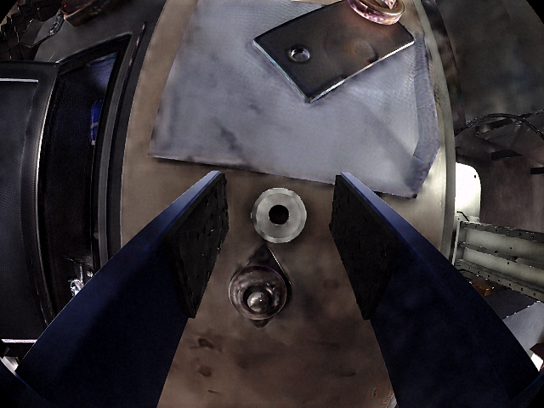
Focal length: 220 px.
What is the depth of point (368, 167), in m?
0.110
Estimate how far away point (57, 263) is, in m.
0.177
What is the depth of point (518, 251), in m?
0.299
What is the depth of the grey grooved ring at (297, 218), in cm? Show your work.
Physical span ≈ 2.5 cm
Opposite edges: (259, 195), (298, 234)
Span in pixels = √((298 - 259)² + (234 - 195)²) = 55 px
Depth = focal length · physical span / span in pixels = 220 · 2.5 / 55 = 10.0 cm
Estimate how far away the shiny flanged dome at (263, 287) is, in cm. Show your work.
Physical span ≈ 2.8 cm
Opposite edges: (241, 268), (283, 305)
Span in pixels = √((283 - 241)² + (305 - 268)²) = 56 px
Depth = focal length · physical span / span in pixels = 220 · 2.8 / 56 = 11.0 cm
